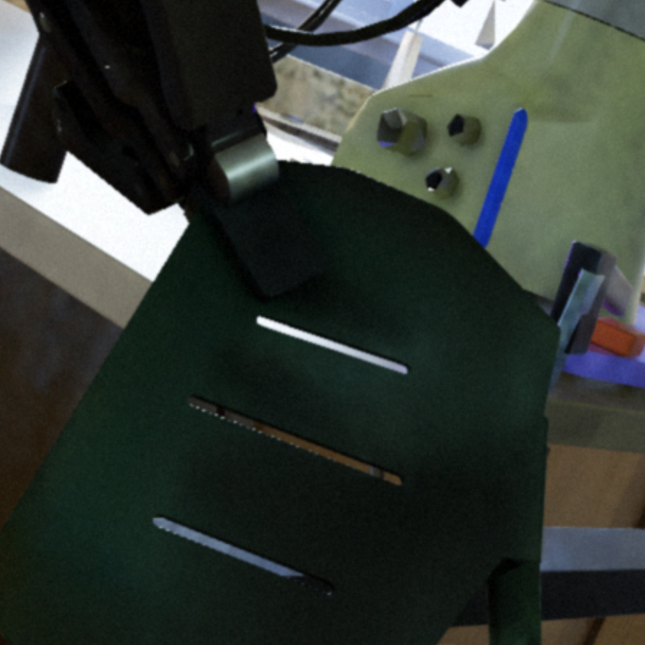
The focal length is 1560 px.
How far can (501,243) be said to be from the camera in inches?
32.21

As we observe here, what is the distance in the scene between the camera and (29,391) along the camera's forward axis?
6.620 feet

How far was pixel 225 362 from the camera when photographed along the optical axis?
41.8 centimetres

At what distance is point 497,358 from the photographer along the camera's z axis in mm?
445

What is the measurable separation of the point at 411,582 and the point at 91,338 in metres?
1.659

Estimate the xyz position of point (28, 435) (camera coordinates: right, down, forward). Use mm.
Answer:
(-381, 147, 2039)

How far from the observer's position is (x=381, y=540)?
415 millimetres

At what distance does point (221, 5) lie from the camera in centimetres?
40.2

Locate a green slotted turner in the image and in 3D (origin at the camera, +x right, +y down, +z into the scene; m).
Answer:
(146, 628), at (-0.044, 0.076, 0.387)

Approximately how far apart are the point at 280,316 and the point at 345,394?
28mm

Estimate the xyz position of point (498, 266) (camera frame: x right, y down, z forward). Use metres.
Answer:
(0.051, -0.016, 0.455)

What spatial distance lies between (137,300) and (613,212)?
1.091 feet

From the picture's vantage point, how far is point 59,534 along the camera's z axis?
0.389 metres

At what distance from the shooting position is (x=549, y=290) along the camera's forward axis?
81.9cm

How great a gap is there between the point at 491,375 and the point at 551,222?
39.0cm
